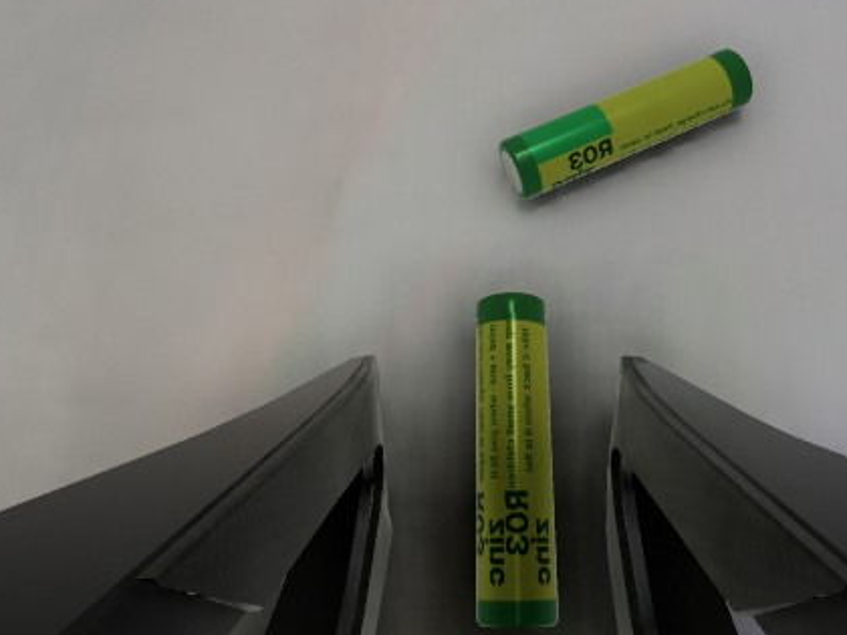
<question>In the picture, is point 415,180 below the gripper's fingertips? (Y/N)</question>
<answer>N</answer>
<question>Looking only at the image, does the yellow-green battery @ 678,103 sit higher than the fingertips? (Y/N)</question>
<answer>Y</answer>
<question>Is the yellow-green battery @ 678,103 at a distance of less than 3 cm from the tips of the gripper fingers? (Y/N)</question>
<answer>N</answer>
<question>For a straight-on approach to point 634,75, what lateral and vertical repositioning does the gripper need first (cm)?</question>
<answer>2.5 cm right / 3.2 cm up</answer>
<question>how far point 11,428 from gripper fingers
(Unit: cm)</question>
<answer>7.1 cm</answer>
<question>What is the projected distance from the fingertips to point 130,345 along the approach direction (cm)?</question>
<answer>1.7 cm</answer>
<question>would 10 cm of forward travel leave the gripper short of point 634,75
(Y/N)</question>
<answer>N</answer>
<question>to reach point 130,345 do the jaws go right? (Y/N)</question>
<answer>N</answer>
